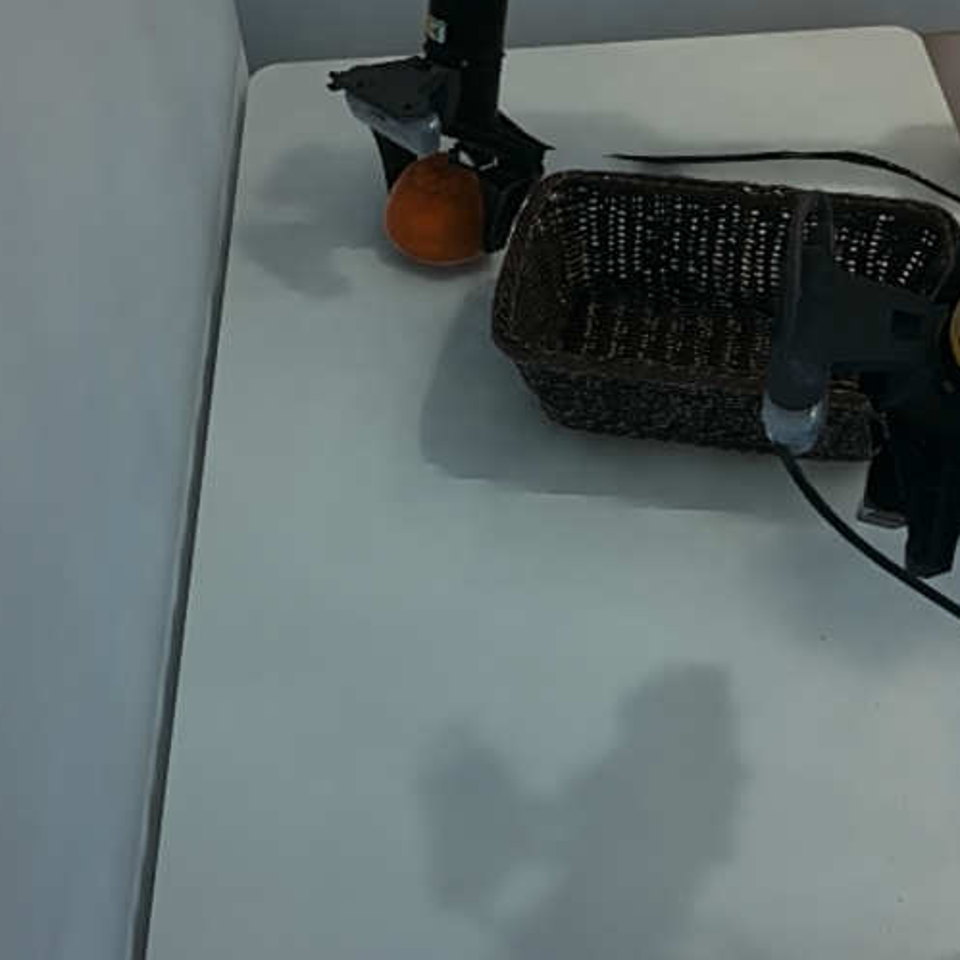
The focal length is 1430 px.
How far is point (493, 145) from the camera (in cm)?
103.4
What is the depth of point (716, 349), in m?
1.023
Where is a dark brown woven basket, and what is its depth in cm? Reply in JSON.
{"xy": [689, 401], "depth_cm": 92.6}
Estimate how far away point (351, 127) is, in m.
1.232
